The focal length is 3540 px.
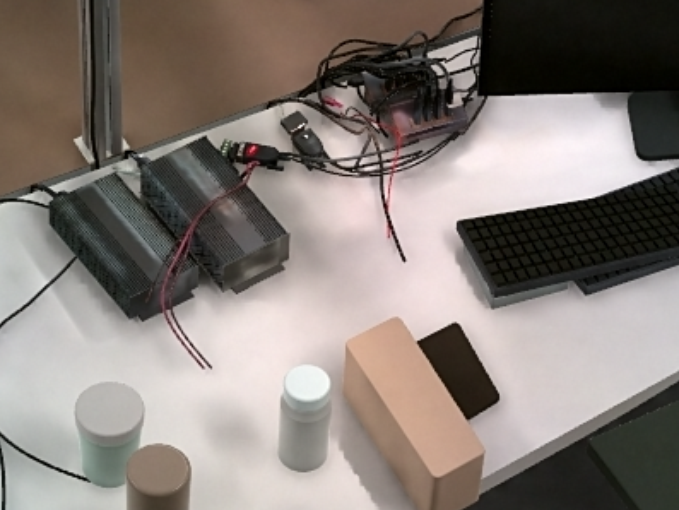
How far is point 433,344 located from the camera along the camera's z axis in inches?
171.86

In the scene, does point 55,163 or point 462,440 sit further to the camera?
point 55,163

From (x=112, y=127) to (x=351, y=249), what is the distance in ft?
1.130

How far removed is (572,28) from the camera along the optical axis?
439.3cm

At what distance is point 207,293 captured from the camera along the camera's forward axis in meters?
4.414

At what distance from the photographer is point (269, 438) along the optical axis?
4.270 m

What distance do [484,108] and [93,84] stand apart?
1.783 ft

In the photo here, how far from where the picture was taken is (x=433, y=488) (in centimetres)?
414.2

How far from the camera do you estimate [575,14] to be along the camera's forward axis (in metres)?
4.375

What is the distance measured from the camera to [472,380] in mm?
4331

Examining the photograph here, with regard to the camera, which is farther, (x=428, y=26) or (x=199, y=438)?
(x=428, y=26)

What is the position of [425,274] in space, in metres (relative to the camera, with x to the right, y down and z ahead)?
(0.108, 0.025, 4.452)

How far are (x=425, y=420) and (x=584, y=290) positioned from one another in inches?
14.28

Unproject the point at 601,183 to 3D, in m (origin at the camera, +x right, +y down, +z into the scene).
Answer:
(0.338, -0.092, 4.566)

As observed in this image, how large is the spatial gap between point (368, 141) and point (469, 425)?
536mm

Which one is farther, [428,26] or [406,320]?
[428,26]

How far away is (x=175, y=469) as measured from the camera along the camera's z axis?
13.351 ft
